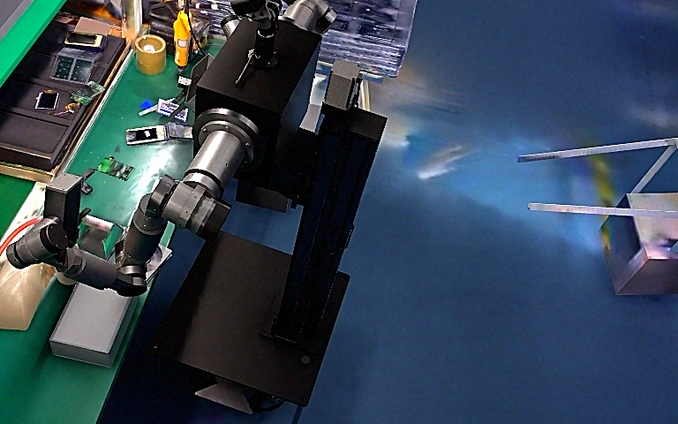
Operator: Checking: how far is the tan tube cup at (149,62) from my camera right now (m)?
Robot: 2.12 m
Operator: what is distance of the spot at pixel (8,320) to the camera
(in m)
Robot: 1.52 m
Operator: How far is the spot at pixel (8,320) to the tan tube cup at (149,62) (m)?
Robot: 0.93 m
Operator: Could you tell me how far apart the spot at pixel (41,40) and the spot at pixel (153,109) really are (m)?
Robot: 0.41 m
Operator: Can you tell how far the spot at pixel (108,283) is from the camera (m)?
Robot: 1.38 m
